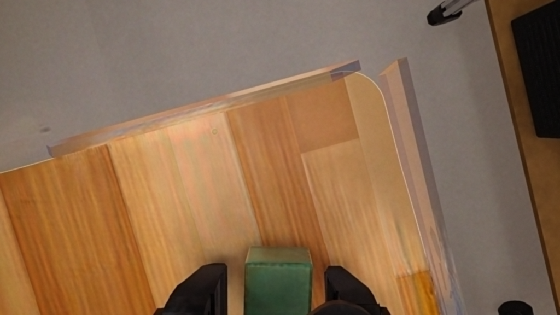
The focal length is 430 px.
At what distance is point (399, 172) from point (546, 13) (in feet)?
1.320

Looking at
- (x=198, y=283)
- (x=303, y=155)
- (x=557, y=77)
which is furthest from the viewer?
(x=557, y=77)

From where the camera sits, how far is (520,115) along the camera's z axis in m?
0.578

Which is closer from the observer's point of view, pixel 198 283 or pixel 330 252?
pixel 198 283

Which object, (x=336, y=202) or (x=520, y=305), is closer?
(x=336, y=202)

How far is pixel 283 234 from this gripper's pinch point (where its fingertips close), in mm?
30

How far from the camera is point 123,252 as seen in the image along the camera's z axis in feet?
0.724

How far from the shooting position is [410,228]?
219 millimetres

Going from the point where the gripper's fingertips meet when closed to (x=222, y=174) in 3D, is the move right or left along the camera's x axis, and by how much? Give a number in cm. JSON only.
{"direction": "left", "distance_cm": 2.6}

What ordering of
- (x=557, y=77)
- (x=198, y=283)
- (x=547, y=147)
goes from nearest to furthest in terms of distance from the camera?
(x=198, y=283) → (x=557, y=77) → (x=547, y=147)

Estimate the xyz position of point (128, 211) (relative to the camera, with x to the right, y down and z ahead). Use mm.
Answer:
(-76, 27, 219)

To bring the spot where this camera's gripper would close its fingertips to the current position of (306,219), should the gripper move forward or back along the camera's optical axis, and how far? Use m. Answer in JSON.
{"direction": "forward", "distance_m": 0.020}

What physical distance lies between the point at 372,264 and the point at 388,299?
0.78 inches

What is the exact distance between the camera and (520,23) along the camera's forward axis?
543 millimetres

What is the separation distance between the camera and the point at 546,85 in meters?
0.525

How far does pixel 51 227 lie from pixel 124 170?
0.048 metres

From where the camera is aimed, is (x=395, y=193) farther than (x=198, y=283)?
Yes

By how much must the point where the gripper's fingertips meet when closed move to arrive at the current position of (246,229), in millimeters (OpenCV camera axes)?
(-15, -25, 21)

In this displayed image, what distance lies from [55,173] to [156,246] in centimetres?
6.2

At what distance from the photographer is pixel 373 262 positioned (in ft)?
0.723

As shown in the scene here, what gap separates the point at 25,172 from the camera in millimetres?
218

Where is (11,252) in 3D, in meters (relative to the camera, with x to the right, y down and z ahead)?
(-0.137, 0.048, 0.221)

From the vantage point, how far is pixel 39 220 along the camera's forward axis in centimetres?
22.0

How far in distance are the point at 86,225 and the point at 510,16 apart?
57.4 cm

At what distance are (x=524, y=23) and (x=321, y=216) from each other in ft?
1.530

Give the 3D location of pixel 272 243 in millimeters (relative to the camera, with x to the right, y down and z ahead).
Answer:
(-4, 43, 220)

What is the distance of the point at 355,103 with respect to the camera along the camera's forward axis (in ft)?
0.703
